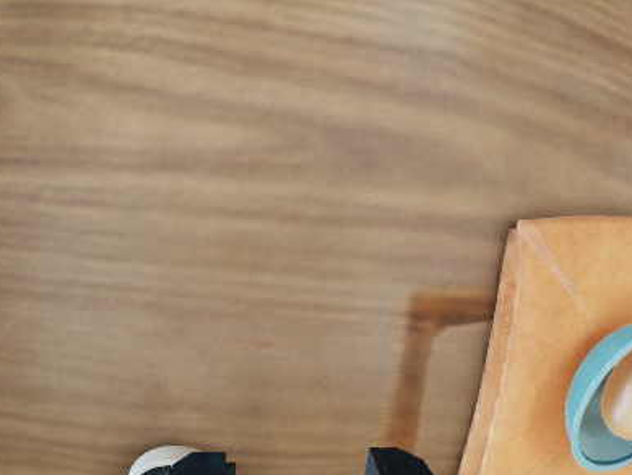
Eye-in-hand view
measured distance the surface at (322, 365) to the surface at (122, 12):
14.1 centimetres.
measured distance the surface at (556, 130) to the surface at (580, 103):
1.5 centimetres.
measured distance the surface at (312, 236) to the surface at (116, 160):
7.0 centimetres.
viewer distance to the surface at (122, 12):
14.4 centimetres.
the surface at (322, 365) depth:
19.0 centimetres.
